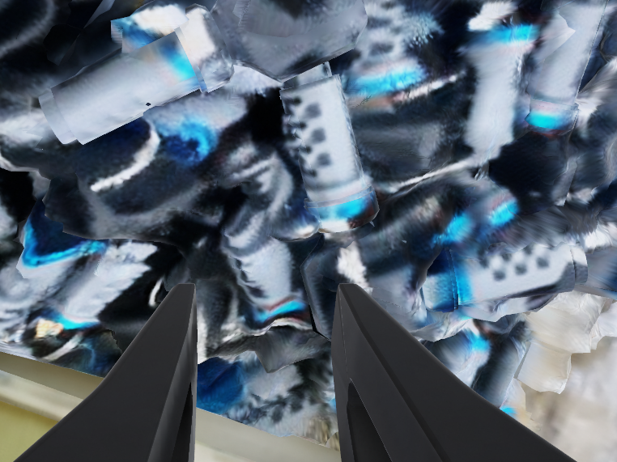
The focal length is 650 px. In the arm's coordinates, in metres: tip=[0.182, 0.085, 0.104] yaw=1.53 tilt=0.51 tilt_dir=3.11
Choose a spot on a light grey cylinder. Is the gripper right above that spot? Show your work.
Light grey cylinder: at (304, 98)
Going straight down, the gripper lands at: (256, 271)
Error right in the picture: about 0.010 m
Error up in the picture: about 0.035 m
Picture right, in the arm's axes = (cos(yaw), sin(yaw)) = (cos(1.53), sin(1.53)) = (0.041, 0.999)
Picture up, in the arm's axes = (-sin(yaw), cos(yaw)) = (-0.999, 0.041)
Move = error right * picture right + error up * picture up = 0.010 * (0.041, 0.999) + 0.035 * (-0.999, 0.041) = (-0.035, 0.011) m
Goal = tip + move = (0.182, 0.085) + (-0.035, 0.011) = (0.147, 0.096) m
Length of the move = sqrt((-0.035)^2 + 0.011^2) = 0.037 m
Lined up (within 0.02 m)? 0.037 >= 0.02, so no
